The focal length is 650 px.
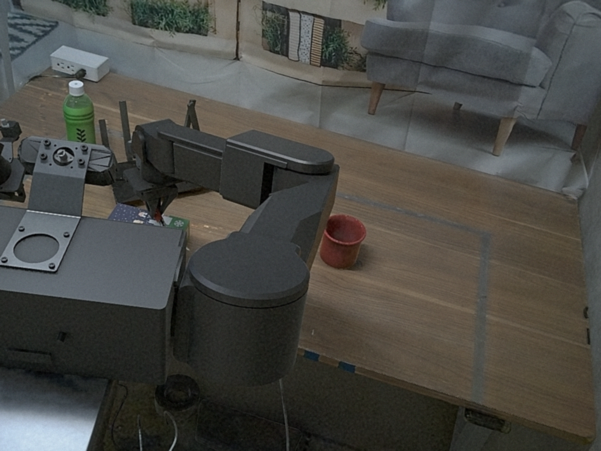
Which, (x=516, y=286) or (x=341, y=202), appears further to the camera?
(x=341, y=202)

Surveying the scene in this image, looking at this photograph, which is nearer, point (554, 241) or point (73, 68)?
point (554, 241)

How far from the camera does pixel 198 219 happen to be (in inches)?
55.95

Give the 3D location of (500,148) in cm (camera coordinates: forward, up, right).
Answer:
(168.6, 20.1, 52.2)

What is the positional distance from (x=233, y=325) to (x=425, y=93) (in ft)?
3.919

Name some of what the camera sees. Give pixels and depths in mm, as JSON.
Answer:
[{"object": "white power box", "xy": [97, 63], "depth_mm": 1765}, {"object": "red cup", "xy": [333, 248], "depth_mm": 1331}]

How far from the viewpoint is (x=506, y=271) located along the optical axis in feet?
4.709

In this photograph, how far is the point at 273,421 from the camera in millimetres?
2014

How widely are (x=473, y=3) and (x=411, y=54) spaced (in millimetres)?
188

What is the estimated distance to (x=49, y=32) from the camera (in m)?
1.859

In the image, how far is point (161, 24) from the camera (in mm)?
1706

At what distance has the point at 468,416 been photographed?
1168mm

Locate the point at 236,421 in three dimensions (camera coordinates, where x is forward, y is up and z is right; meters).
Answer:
(1.995, -0.604, -0.198)

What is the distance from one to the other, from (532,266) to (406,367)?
0.451 meters

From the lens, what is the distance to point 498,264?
4.750 feet

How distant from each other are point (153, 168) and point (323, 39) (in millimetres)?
648

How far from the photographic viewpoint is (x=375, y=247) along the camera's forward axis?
1433 mm
